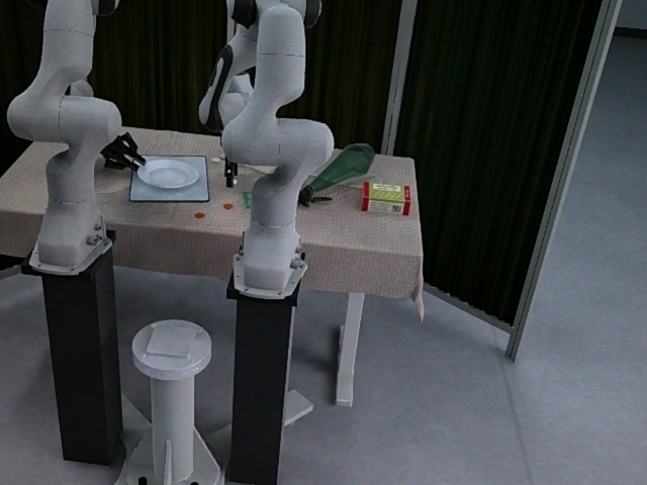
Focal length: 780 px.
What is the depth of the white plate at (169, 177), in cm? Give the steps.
Actual span ≈ 18.2 cm
Edge pixels: (137, 173), (199, 173)
Span in the image = 199 - 137 = 62 px
Depth = focal length * actual span / span in the image = 780 * 18.2 / 62 = 229.0 cm
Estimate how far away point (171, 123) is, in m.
2.847
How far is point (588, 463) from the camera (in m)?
2.474
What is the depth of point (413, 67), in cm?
272.8
